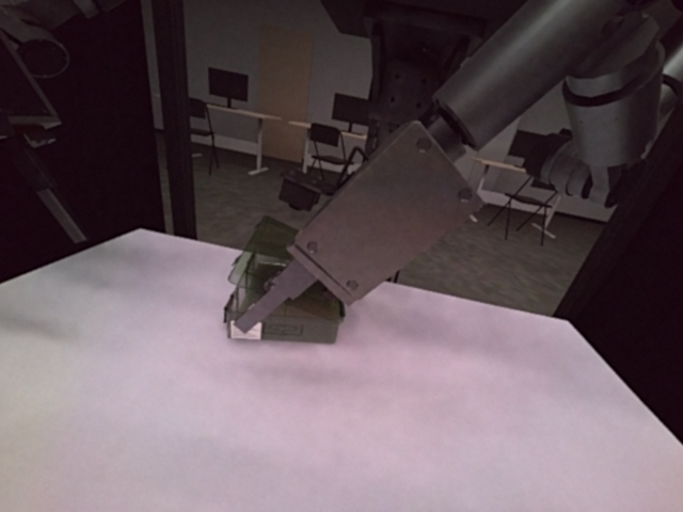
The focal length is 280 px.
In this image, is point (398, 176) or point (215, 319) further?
point (215, 319)

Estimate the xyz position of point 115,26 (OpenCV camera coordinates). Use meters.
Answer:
(-0.891, -0.917, 1.186)

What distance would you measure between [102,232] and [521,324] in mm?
1600

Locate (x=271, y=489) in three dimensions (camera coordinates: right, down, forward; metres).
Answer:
(-0.049, 0.169, 0.207)

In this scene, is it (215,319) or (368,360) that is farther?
(215,319)

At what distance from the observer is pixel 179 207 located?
147.7cm

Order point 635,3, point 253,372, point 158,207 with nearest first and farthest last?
point 635,3
point 253,372
point 158,207

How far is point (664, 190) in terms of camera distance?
1.084 meters

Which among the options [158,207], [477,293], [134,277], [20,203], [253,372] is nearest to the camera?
[253,372]

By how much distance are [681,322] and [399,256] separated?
1433mm

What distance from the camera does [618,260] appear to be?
1.225 meters

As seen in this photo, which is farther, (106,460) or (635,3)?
(106,460)

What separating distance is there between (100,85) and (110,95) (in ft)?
0.138

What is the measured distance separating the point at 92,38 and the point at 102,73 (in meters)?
0.106

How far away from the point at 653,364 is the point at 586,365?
40.90 inches

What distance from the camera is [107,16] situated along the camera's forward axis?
1.134 metres

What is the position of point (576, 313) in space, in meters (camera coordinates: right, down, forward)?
(1.201, 0.291, 1.361)

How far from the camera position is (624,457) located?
263 mm

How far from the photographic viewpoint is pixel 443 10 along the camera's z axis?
33.2 cm

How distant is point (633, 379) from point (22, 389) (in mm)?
1655

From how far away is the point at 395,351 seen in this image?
351 mm

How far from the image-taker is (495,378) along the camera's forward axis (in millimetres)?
334

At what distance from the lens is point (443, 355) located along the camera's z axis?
14.04 inches
